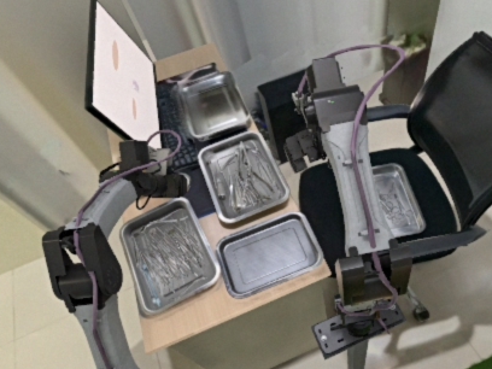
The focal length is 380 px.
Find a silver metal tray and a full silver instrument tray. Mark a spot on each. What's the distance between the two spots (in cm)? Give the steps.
Silver metal tray: pixel (293, 240), depth ≈ 103.9 cm
Full silver instrument tray: pixel (124, 229), depth ≈ 109.4 cm
Difference across the image ≈ 48.7 cm
Depth difference = 109.4 - 103.9 = 5.5 cm
Total distance = √(difference across the image² + depth difference²) = √(48.7² + 5.5²) = 49.0 cm
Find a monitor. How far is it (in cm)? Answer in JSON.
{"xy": [122, 110], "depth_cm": 103.9}
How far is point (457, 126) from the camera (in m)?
1.180
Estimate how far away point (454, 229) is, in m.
1.291
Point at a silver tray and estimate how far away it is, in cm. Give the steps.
Location: (200, 100)
Edge pixels: (184, 115), (242, 97)
Apparent span = √((242 - 184)² + (115 - 97)²) = 61 px
Physical span ≈ 20.6 cm
Depth = focal length · physical span / apparent span = 380 · 20.6 / 61 = 128.3 cm
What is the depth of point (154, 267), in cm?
103.2
